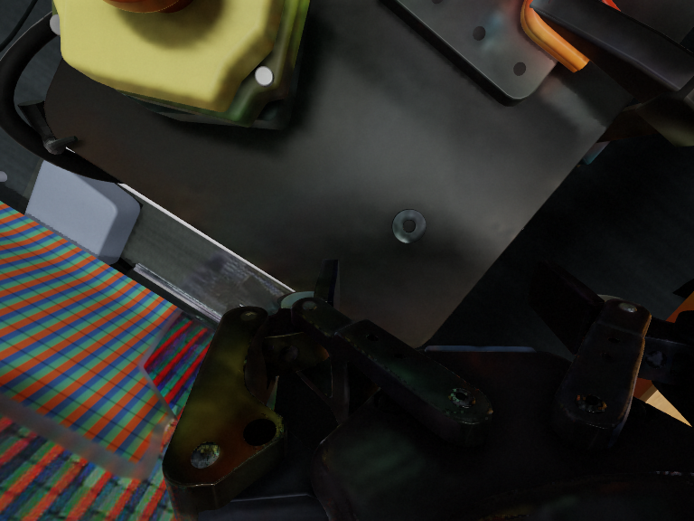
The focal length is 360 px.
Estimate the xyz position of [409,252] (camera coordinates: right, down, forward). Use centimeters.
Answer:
(3.6, -0.4, 20.3)

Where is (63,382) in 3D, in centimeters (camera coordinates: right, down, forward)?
(-48.0, 20.6, 60.3)

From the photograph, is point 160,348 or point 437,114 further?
point 160,348

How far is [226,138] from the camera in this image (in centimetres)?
19.0

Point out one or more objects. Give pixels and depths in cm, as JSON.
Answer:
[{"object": "washer", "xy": [419, 232], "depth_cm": 19.8}]

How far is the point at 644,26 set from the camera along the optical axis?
0.142 meters

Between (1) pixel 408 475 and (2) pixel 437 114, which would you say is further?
(2) pixel 437 114

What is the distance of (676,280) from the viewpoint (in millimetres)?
1078

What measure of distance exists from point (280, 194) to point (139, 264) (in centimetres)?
106.4

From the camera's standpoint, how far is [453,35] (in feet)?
0.544

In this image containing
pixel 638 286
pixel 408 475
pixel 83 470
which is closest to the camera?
pixel 408 475

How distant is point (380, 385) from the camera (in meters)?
0.083

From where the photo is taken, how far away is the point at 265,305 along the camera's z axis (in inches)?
43.70

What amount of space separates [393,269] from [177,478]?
158mm

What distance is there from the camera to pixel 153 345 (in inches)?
31.37

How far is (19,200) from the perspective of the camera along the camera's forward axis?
104.2 centimetres

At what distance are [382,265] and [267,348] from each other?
108mm
